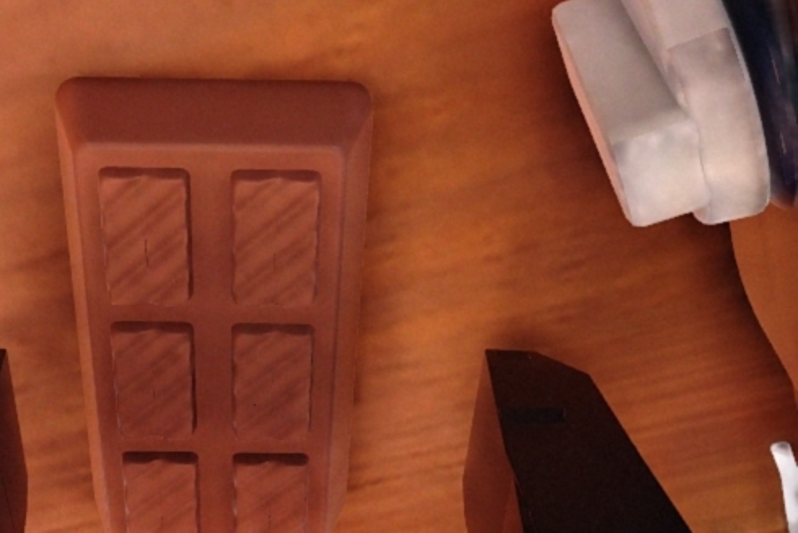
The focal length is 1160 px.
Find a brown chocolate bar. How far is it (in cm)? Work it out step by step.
Location: (258, 243)
Edges: (74, 304), (359, 304)
Apparent span = 359 - 74 = 285 px
Physical span ≈ 3.3 cm
Distance from the camera = focal length × physical span / apparent span = 1160 × 3.3 / 285 = 13.4 cm
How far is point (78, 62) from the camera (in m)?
0.126
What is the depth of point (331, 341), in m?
0.133
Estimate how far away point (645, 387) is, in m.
0.152
